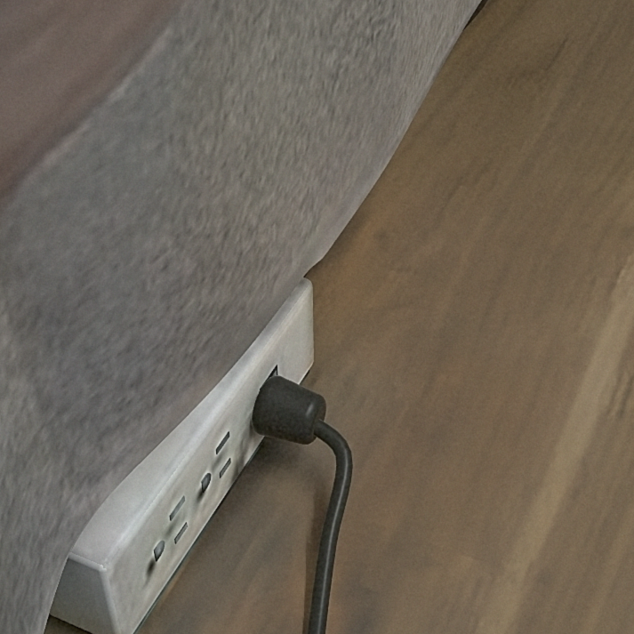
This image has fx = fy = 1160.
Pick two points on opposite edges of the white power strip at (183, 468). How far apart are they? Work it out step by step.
Physical size ≈ 14.4 cm
Edges: (78, 628), (309, 280)
Size in pixels = √((309 − 78)² + (628 − 280)²) = 418 px
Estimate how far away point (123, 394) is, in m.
0.33
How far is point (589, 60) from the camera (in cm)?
63.1
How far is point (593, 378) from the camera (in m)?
0.46
